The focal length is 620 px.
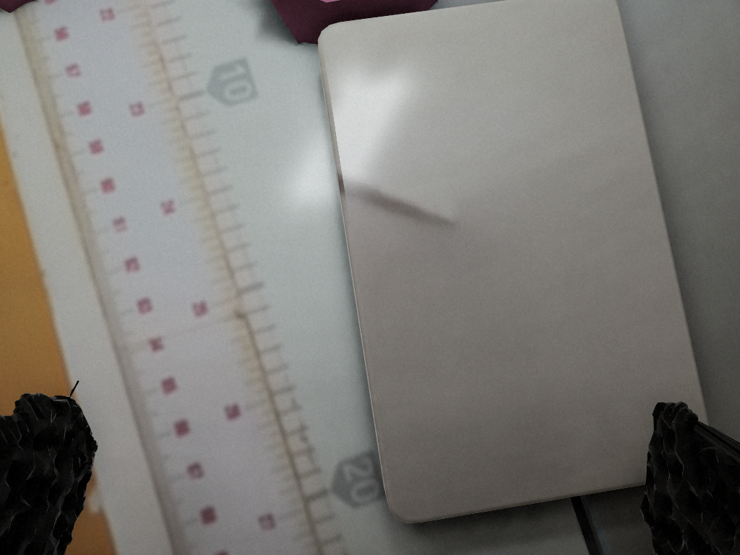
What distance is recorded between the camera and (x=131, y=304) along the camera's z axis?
5.68 inches

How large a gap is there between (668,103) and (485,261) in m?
0.067

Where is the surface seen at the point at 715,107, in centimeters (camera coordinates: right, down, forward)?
(8.7, -4.3, 15.5)

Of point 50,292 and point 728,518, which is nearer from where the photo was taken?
point 728,518

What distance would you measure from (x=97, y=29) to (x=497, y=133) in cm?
10.1

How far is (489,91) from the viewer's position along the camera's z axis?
5.46 inches

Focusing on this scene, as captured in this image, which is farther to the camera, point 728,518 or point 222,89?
point 222,89

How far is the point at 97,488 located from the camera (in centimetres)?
13.9

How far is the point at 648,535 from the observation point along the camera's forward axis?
0.466ft

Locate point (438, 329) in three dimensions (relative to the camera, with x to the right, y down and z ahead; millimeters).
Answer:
(15, 11, 132)

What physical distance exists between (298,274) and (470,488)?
0.061m

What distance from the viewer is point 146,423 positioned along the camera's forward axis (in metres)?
0.141

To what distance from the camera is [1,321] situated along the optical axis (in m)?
0.143

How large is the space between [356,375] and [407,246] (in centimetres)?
3.3

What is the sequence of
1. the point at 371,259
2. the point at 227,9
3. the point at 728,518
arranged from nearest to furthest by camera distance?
1. the point at 728,518
2. the point at 371,259
3. the point at 227,9

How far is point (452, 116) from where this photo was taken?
13.8 centimetres

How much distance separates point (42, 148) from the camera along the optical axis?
5.82 inches
